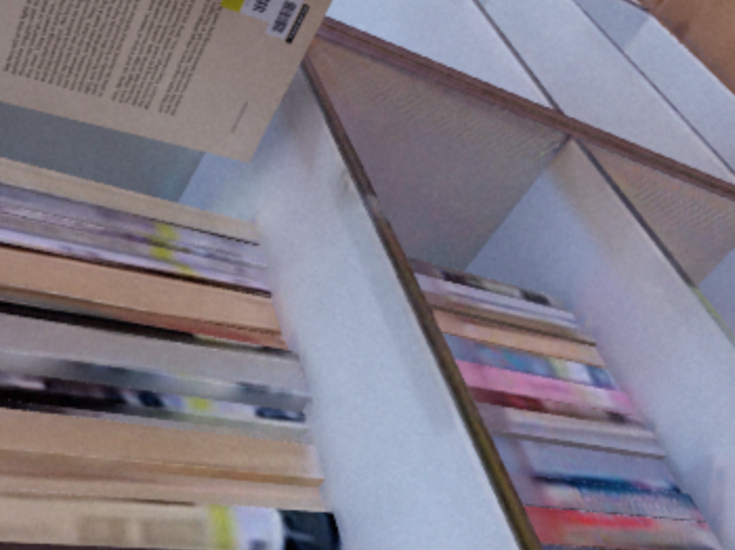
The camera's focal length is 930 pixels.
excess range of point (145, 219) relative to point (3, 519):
17.9 cm
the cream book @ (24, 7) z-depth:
48.6 cm
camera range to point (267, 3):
52.5 cm
